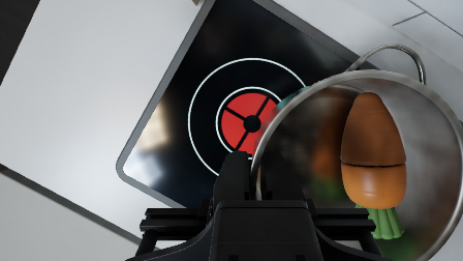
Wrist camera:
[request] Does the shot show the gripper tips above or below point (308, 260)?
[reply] above
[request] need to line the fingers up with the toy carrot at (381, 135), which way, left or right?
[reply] right
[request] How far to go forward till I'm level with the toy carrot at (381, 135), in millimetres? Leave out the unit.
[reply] 6
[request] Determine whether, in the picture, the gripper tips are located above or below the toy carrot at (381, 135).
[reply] below
